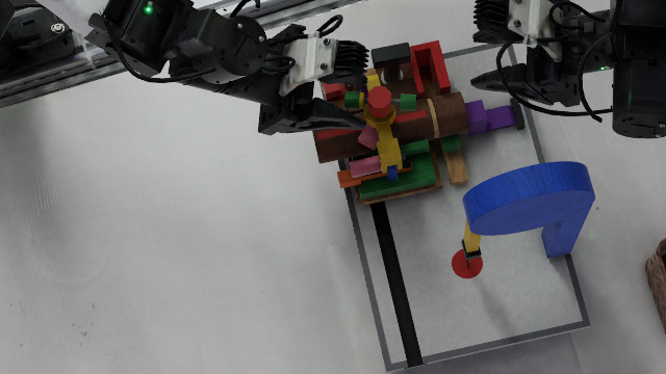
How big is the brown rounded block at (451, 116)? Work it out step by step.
True size: about 4.5 cm
Opposite edges: (446, 94), (455, 133)
Apparent size = sqrt((455 - 446)^2 + (133 - 94)^2) = 40 px
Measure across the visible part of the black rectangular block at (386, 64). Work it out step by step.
True size: about 4.2 cm
Opposite edges: (373, 67), (412, 59)
Apparent size = sqrt((412 - 373)^2 + (67 - 59)^2) = 40 px
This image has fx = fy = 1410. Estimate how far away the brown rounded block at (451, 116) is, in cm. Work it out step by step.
Distance from the camera = focal length * true size / apparent size = 1410 * 4.5 / 40 = 158.6 cm
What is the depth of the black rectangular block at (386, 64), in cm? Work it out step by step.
Distance from the camera = focal length * true size / apparent size = 1410 * 4.2 / 40 = 148.1 cm
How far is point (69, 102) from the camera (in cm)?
169.1
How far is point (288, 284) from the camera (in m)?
1.611
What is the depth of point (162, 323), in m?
1.605
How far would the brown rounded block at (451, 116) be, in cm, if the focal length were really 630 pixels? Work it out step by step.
Distance from the camera = focal length * true size / apparent size = 630 * 4.5 / 40 = 70.9 cm
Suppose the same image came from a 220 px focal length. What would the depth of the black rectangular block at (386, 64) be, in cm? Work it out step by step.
Distance from the camera = focal length * true size / apparent size = 220 * 4.2 / 40 = 23.1 cm
